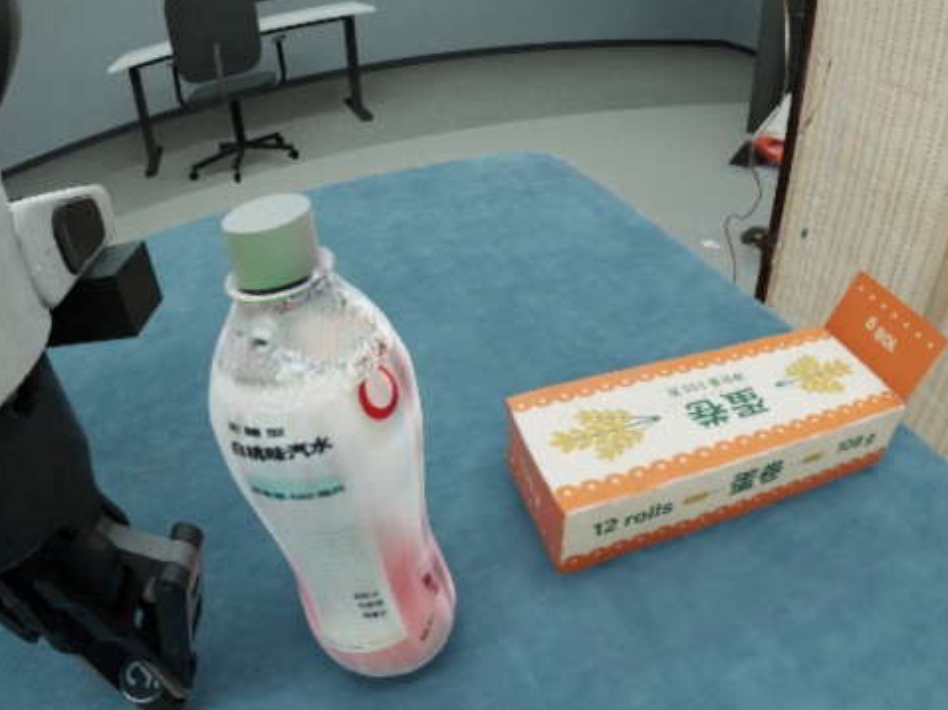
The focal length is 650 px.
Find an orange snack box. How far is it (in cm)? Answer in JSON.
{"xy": [578, 453], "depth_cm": 32.0}
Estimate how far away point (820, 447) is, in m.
0.339
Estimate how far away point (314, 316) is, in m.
0.163
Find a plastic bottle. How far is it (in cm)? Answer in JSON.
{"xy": [306, 344], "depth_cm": 16.2}
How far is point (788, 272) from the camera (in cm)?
136.7
